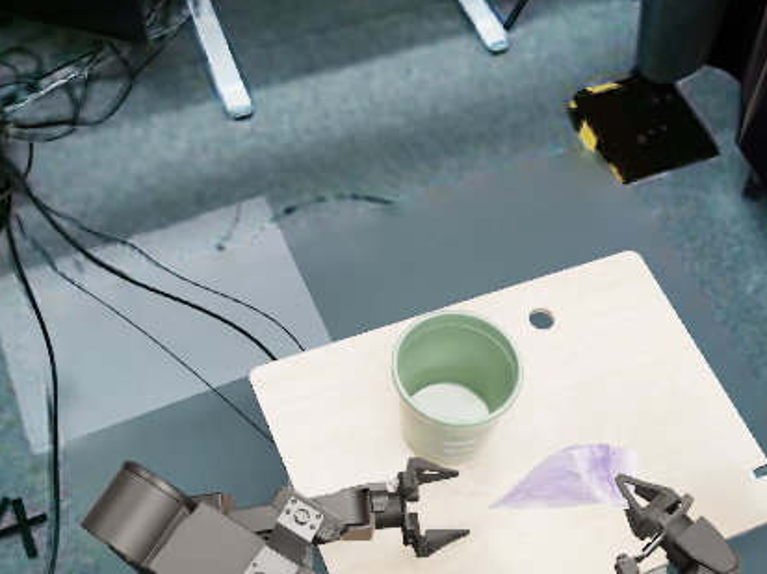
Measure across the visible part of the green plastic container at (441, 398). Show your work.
Physical size ≈ 20.6 cm
Edge pixels: (392, 356), (505, 413)
Size in the image = √((505 - 392)² + (413 - 356)²) = 127 px
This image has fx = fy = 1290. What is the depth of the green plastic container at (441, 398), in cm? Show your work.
Distance = focal length · physical size / size in the image = 1290 · 20.6 / 127 = 209.2 cm
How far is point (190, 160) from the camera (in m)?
3.340
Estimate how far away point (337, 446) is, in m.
2.214
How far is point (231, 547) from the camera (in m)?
1.620
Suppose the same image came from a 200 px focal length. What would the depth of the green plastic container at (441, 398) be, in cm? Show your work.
Distance = focal length · physical size / size in the image = 200 · 20.6 / 127 = 32.4 cm
